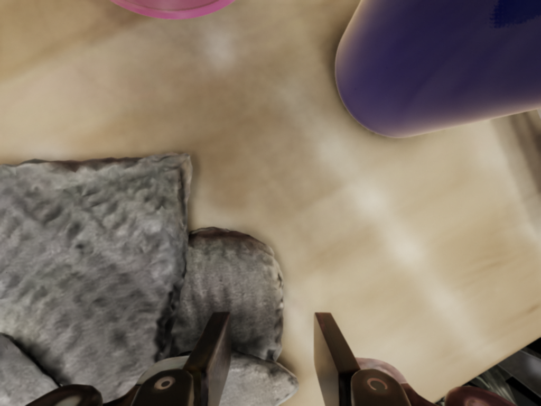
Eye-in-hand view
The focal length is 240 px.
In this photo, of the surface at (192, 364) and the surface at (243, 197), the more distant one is the surface at (243, 197).
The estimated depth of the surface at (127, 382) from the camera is 10.5 cm.
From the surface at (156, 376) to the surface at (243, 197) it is 7.3 cm.
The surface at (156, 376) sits 5.7 cm from the camera.
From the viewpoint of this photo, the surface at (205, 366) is 6.5 cm away.
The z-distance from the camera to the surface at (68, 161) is 10.2 cm.
